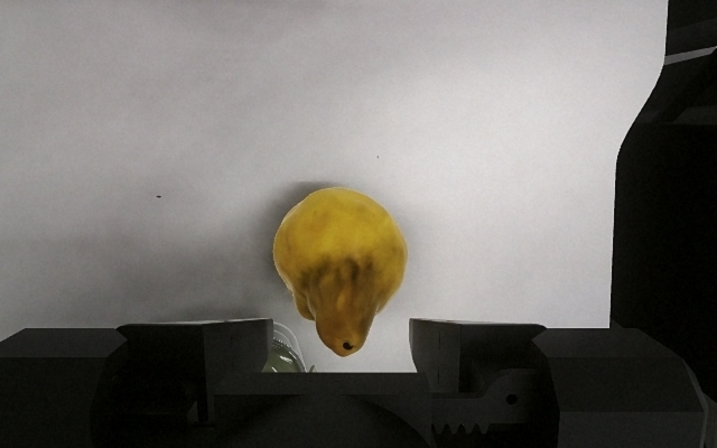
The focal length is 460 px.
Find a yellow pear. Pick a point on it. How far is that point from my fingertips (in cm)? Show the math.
Where the fingertips would meet: at (341, 326), depth ≈ 20.8 cm
Yellow pear: at (344, 233), depth ≈ 21.8 cm
Forward = object depth − fingertip depth = 21.8 − 20.8 = 1.0 cm
Right of the fingertips ≈ 0.1 cm
Down from the fingertips ≈ -4.2 cm
Distance = √(forward² + right² + down²) = √(1.0² + 0.1² + (-4.2)²) = 4.3 cm
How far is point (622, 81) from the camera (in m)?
0.258
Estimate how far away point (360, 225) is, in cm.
22.0
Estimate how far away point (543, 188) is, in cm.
27.2
